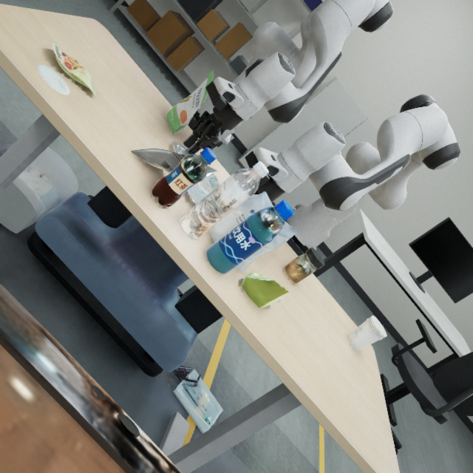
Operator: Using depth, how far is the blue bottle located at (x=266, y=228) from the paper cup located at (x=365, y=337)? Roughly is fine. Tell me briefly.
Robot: Approximately 2 feet.
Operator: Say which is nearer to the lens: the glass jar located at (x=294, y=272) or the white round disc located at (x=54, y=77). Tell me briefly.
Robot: I'd say the white round disc.
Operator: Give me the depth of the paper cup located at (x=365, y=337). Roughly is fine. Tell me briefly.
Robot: 5 feet, roughly.
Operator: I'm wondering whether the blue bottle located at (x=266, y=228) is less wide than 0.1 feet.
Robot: no
